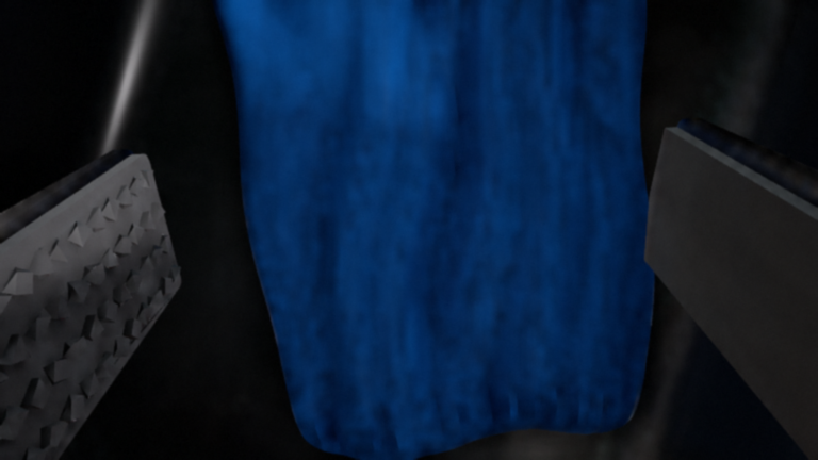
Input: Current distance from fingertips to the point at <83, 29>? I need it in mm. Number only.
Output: 204
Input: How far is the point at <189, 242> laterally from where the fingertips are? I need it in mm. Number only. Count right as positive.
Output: -101
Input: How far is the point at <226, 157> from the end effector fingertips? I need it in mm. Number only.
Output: 183
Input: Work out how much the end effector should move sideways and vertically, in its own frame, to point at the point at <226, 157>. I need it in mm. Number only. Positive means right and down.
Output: -84, 42
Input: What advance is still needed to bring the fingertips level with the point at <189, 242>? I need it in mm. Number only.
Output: 140
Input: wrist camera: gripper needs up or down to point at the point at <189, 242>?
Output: down
